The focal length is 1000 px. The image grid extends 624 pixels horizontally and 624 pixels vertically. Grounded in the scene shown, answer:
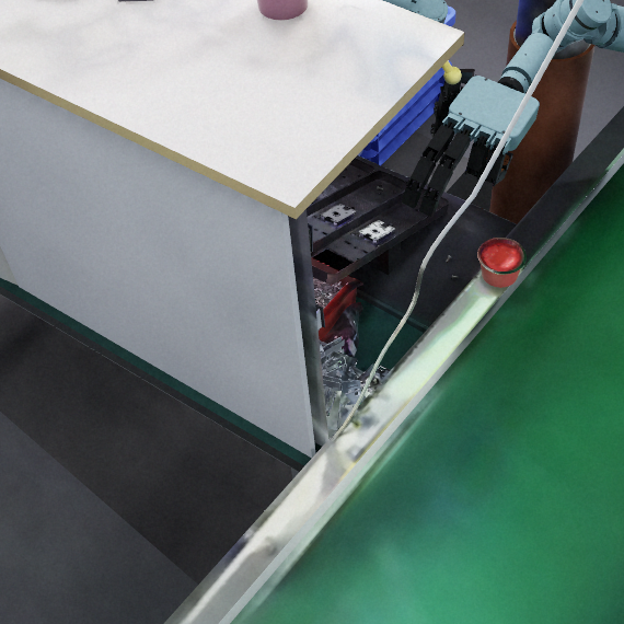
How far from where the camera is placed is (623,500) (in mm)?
1327

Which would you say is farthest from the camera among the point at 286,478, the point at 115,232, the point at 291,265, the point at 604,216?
the point at 286,478

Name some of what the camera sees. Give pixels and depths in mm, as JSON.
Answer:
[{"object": "red cup", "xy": [507, 253], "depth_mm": 1527}]

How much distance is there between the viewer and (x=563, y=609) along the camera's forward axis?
1241 mm

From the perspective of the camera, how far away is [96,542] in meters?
2.181

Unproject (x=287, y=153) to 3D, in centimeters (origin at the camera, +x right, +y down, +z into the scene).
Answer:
(-2.5, -16.2, 102.3)

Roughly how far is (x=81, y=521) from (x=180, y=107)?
137.4 centimetres

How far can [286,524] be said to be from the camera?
130.8 centimetres

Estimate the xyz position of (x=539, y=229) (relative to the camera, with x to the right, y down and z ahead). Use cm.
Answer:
(36.7, -13.4, 160.4)

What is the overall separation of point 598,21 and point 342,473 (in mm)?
741

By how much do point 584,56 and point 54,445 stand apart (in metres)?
1.447

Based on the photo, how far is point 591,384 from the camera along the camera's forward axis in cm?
145.0

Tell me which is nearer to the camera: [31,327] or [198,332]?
[198,332]

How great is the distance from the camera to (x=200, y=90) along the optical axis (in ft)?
3.592

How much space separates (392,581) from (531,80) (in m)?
0.732

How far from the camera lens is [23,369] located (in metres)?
2.487

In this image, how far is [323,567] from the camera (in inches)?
51.27

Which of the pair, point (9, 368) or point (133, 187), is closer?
point (133, 187)
